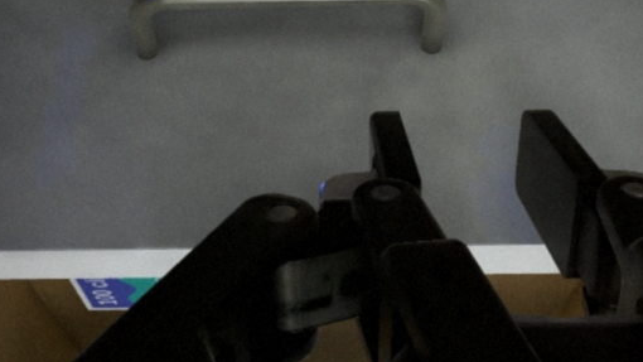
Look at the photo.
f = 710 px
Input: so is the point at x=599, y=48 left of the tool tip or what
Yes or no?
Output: no
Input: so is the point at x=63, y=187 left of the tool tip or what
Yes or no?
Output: yes
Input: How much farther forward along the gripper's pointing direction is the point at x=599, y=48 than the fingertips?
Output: 8.6 centimetres
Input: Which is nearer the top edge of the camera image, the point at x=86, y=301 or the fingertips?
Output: the fingertips
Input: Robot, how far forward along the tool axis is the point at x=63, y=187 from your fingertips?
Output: 3.7 centimetres
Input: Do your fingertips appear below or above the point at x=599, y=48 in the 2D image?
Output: below
